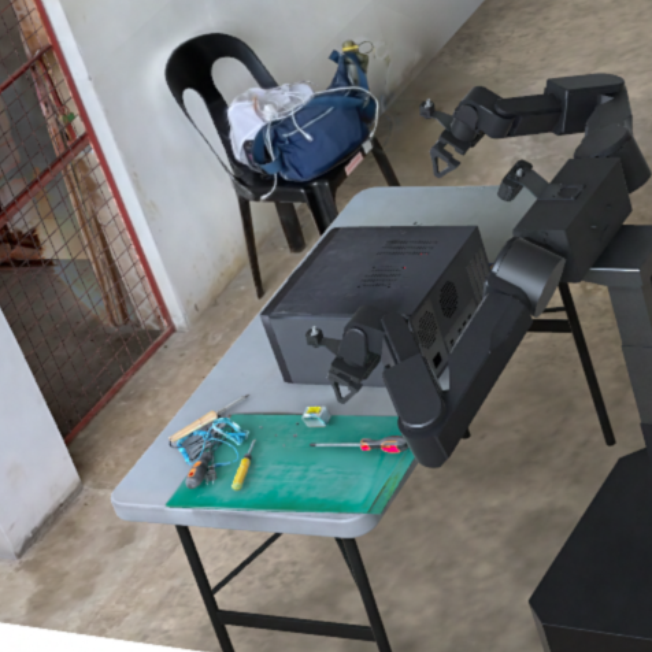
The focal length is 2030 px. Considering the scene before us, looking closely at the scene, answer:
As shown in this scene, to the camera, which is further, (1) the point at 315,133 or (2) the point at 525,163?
(1) the point at 315,133

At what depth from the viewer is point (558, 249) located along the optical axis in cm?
374.0

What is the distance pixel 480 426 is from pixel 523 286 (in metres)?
1.568

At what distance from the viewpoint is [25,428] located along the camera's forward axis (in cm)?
528.3

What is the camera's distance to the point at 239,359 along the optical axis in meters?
4.395

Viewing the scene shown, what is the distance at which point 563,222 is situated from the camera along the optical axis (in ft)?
12.235

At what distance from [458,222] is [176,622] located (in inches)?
46.76

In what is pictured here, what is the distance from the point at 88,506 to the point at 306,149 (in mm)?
1166

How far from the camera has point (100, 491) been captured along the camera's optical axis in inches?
214.82

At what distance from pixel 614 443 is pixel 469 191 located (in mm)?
737

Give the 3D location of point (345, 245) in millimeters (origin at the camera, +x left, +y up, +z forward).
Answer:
(-42, 171, 4317)

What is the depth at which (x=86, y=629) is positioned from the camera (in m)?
4.965

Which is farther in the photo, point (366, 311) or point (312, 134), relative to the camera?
point (312, 134)

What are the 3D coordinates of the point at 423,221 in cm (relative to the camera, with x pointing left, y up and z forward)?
(-22.6, 24.2, 468.1)

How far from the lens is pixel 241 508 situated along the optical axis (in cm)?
390.3

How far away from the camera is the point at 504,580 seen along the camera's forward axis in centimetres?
464.8

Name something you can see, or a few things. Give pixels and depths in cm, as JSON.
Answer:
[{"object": "blue bag", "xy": [333, 136], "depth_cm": 569.3}]

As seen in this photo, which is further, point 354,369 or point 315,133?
point 315,133
